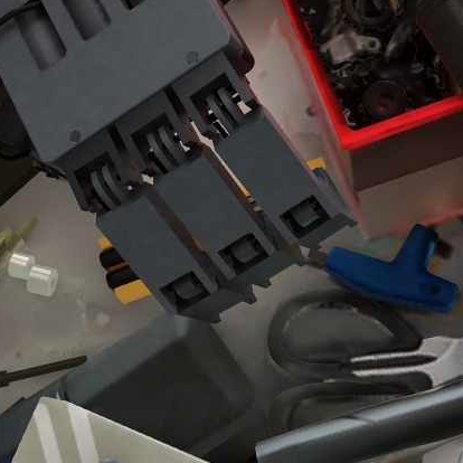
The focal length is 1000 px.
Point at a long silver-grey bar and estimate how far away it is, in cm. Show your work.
Pixel: (317, 442)
Edge pixels: (436, 387), (449, 438)
Span in the image = √((449 - 436)² + (438 - 387)²) = 53 px
True span ≈ 2.5 cm
Distance = focal length · true span / span in the image = 1000 · 2.5 / 53 = 47.2 cm
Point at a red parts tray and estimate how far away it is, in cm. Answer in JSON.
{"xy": [447, 134], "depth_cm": 56.0}
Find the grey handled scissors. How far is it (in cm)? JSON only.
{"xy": [379, 376], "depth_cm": 59.0}
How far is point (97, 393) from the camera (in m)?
0.556
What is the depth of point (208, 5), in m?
0.428
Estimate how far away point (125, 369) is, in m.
0.557
